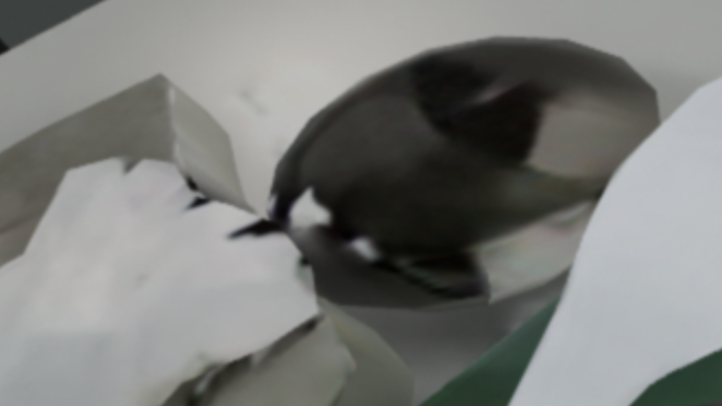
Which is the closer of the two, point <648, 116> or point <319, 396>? point <319, 396>
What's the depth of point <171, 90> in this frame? 39.2 cm
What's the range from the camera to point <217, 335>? 29.4 cm
